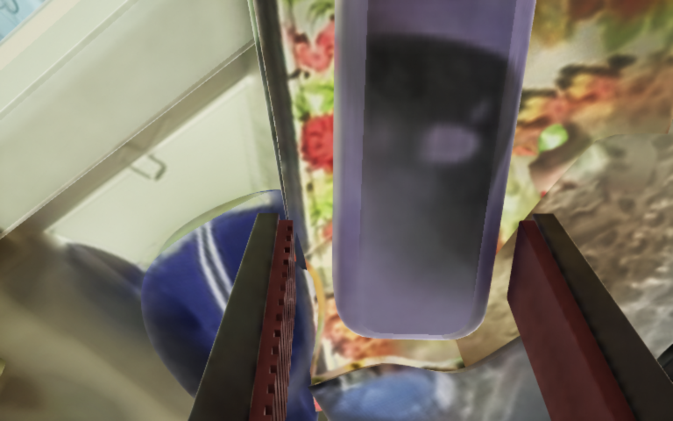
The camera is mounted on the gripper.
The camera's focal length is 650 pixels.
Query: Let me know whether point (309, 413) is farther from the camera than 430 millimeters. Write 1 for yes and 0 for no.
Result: 0
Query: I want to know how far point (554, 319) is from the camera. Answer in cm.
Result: 11.6 centimeters
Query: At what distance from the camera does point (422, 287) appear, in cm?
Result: 13.8 centimeters
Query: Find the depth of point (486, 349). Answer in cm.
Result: 18.4 centimeters
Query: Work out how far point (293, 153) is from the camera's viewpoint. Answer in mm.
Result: 154 millimeters
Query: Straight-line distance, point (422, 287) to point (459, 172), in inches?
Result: 1.1 inches
